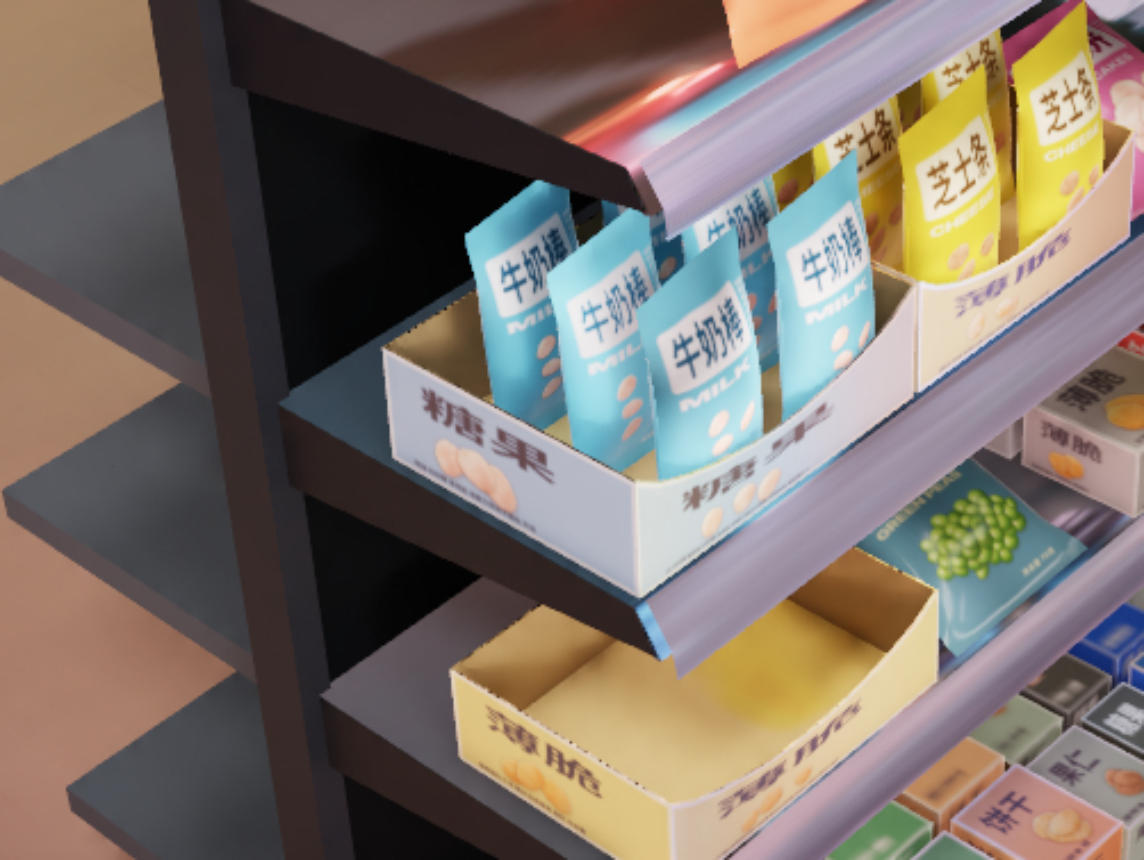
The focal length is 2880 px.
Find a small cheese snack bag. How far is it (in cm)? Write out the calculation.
Pixel: (962, 140)
Edge pixels: (946, 96), (953, 282)
Size in pixels = √((953 - 946)² + (282 - 96)²) = 186 px
True size ≈ 13.1 cm
Distance = focal length · true size / size in pixels = 2880 · 13.1 / 186 = 202.8 cm
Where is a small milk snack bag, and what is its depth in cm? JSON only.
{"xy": [689, 343], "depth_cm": 181.7}
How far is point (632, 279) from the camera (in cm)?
188.5
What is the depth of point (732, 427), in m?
1.864
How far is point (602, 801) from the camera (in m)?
2.023
